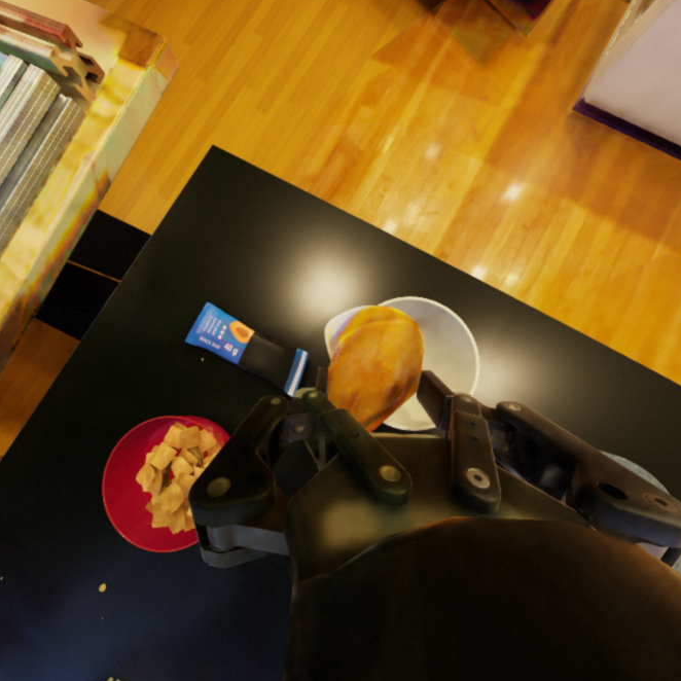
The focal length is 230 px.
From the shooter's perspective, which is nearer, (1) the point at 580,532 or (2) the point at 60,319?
(1) the point at 580,532

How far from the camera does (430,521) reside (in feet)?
0.201

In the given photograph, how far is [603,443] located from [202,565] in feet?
1.477

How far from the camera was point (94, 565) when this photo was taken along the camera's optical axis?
0.223m

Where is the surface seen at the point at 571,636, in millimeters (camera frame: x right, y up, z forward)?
(23, -30, 24)

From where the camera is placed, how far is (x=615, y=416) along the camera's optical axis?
0.275 m

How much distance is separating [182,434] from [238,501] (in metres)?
0.225

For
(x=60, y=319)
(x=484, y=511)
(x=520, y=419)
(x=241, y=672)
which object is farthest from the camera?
(x=60, y=319)

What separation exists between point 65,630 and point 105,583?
5.9cm

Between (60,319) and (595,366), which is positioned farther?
(60,319)

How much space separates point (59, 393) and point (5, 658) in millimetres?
273

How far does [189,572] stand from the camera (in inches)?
8.99

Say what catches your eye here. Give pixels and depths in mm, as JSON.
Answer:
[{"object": "snack bar packet", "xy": [208, 335], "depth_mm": 247}]

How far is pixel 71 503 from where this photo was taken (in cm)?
22.9

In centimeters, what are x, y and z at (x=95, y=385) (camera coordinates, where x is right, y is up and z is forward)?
(-28.5, -5.1, 24.6)

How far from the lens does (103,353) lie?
0.823ft

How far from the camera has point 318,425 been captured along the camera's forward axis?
0.322ft

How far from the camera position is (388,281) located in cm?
28.1
